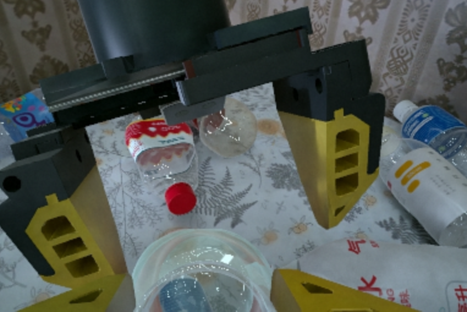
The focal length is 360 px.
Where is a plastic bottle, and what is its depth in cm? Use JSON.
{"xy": [457, 197], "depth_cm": 34.0}
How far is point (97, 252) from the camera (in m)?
0.142
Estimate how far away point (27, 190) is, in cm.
12.4
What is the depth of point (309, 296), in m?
0.072
